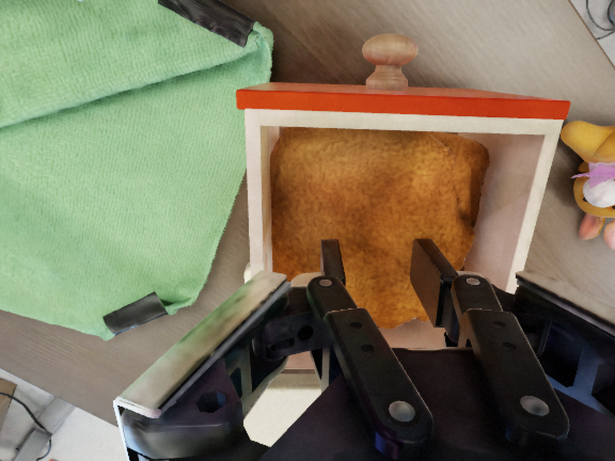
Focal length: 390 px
Input: The spot at (203,77) — depth? Answer in a sentence.
Output: From where the picture was taken, the spot at (203,77) is about 8.4 in away.
Input: Tell me how far into the scene the spot at (83,352) sits, measured from the camera. Answer in a sentence.
Output: The photo places the spot at (83,352) at a depth of 12.2 in.
Input: How far from the camera would you say the spot at (554,406) is? Answer in a sentence.
Output: Seen from the camera, the spot at (554,406) lies at a depth of 2.9 in.
Input: Which is farther out, the spot at (493,1) or the spot at (470,432)? Answer in a sentence.
Output: Looking at the spot at (493,1) and the spot at (470,432), the one further back is the spot at (493,1).
Input: what is distance of the spot at (278,365) to the camera
Answer in a sentence.
Output: Along the camera's viewing axis, the spot at (278,365) is 4.8 in out.
Input: Distance of the spot at (126,376) from camera < 6 in?
Output: no
Input: How far is the spot at (470,432) located from the spot at (83,352)? Reply in plain English.
Output: Straight-line distance, the spot at (470,432) to the spot at (83,352): 12.6 in.
